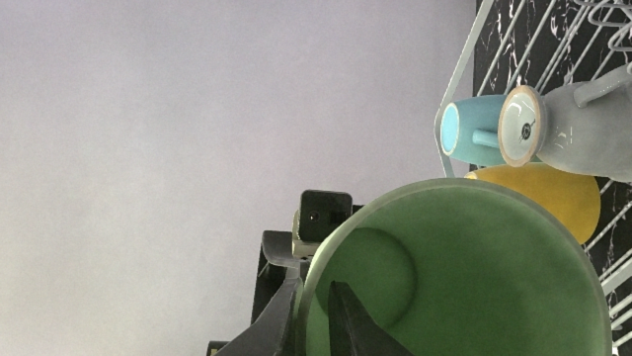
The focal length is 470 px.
Taking depth into account, the surface at (548, 1) and the white wire dish rack at (621, 6) are 202 millimeters apart.
The surface at (360, 194) sits deeper in the scene than the white wire dish rack at (621, 6), by 428 millimeters.
Of the surface at (296, 213) and the surface at (542, 310), the one in front from the camera's view is the surface at (542, 310).
Between the surface at (568, 278) and the surface at (543, 157), the one that lies farther from the camera is the surface at (543, 157).
Straight-line distance, the surface at (296, 213) to the surface at (542, 310): 254 millimeters.
